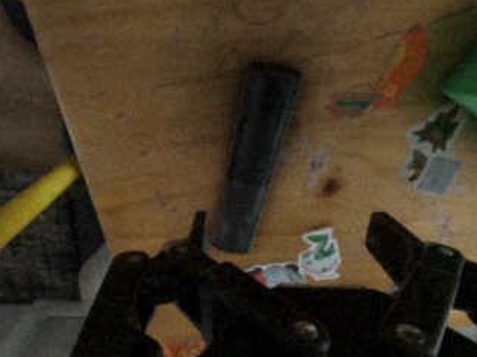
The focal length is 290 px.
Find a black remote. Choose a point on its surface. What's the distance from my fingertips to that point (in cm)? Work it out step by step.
Where the fingertips would meet: pixel (284, 216), depth ≈ 16.9 cm
Black remote: pixel (274, 85), depth ≈ 18.8 cm
Forward = object depth − fingertip depth = 18.8 − 16.9 = 1.9 cm
Right of the fingertips ≈ -0.1 cm
Down from the fingertips ≈ -8.5 cm
Total distance = √(forward² + right² + down²) = √(1.9² + (-0.1)² + (-8.5)²) = 8.7 cm
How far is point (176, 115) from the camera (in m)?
0.215
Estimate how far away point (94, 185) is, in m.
0.243
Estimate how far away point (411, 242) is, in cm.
11.8
